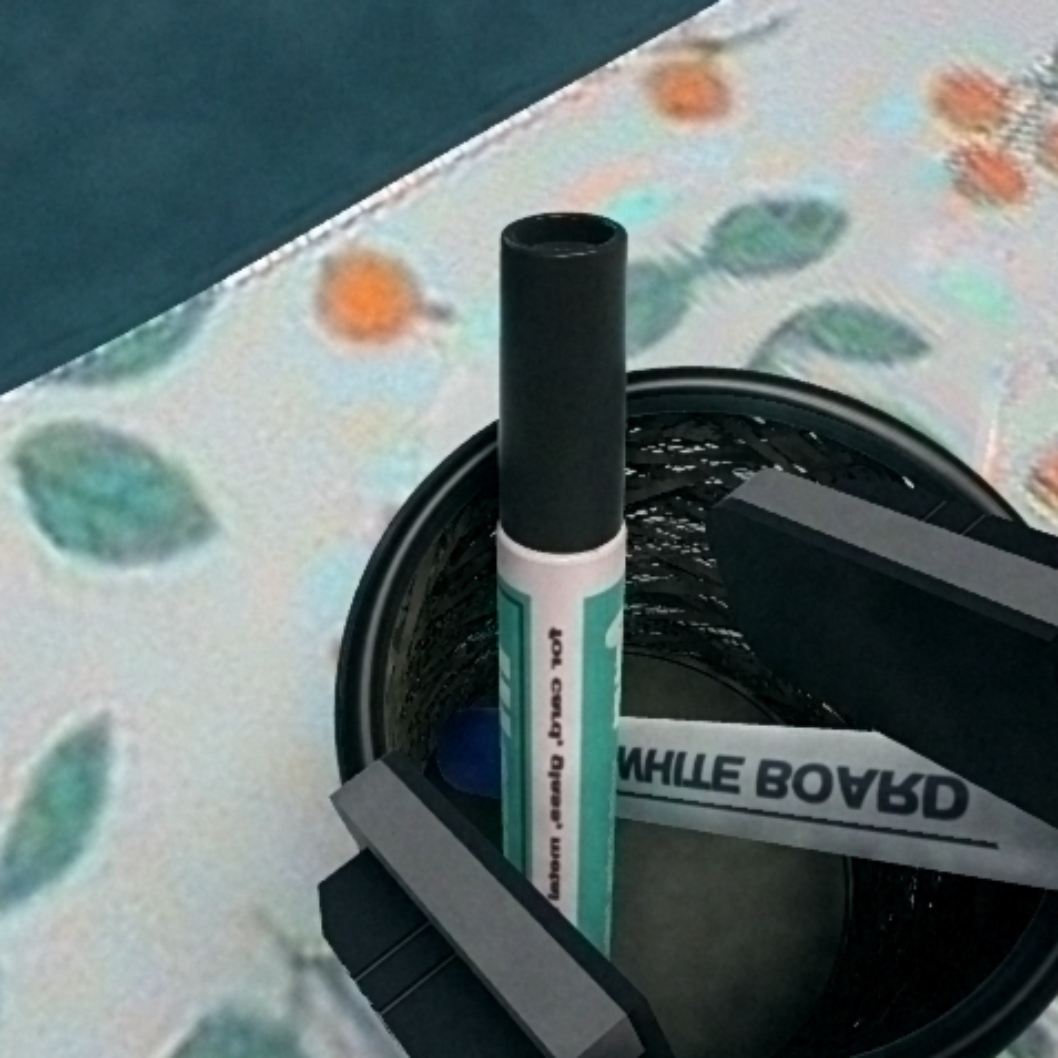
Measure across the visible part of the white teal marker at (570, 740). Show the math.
Actual size ≈ 1.6 cm
Opposite edges: (501, 740), (618, 740)
Size in the image = 618 − 501 = 117 px
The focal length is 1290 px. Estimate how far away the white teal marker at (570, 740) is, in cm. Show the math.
Distance from the camera = focal length × actual size / size in the image = 1290 × 1.6 / 117 = 17.6 cm
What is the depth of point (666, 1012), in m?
0.22
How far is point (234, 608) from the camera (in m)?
0.25
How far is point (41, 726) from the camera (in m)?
0.24
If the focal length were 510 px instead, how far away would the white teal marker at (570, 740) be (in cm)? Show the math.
Distance from the camera = focal length × actual size / size in the image = 510 × 1.6 / 117 = 7.0 cm
